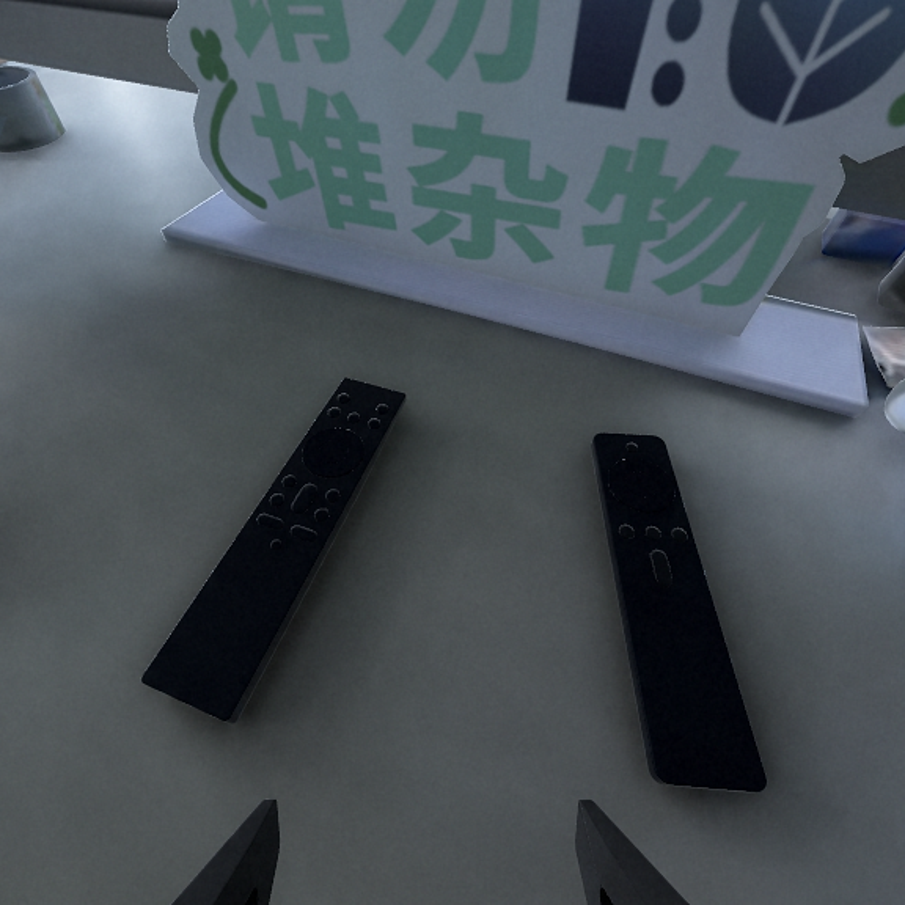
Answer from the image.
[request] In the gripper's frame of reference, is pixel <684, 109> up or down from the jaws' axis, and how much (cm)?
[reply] Estimate: 21.7 centimetres up.
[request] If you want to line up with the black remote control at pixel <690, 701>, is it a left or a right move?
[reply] Right.
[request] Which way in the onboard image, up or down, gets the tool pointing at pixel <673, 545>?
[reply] The answer is up.
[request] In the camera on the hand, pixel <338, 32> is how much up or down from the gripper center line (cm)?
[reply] Looks like 27.5 centimetres up.
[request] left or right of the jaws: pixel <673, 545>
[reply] That's right.
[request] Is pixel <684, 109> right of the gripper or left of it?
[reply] For pixel <684, 109>, it's right.
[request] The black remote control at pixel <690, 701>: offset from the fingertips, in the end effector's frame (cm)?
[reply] Move the gripper 9.5 centimetres right, 1.7 centimetres down and 5.9 centimetres forward.
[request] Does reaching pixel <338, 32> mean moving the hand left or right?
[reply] left
